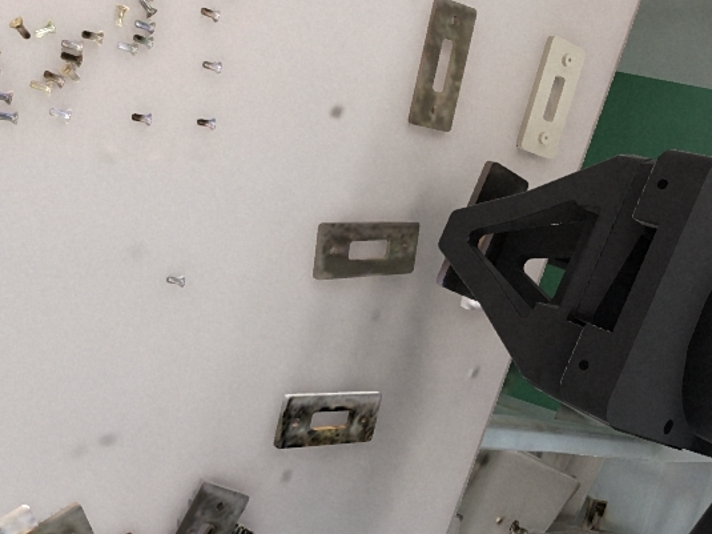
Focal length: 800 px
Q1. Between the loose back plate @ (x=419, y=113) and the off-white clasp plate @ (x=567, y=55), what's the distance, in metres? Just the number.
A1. 0.078

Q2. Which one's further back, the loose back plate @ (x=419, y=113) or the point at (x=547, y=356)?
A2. loose back plate @ (x=419, y=113)

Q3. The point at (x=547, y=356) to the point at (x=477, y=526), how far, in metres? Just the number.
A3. 0.879

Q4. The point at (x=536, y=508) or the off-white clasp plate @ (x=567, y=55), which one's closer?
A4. off-white clasp plate @ (x=567, y=55)

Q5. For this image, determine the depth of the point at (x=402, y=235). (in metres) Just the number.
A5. 0.301

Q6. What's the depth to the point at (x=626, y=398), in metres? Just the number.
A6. 0.182

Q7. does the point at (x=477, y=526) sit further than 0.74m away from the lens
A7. Yes.

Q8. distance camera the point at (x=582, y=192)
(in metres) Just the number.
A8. 0.222

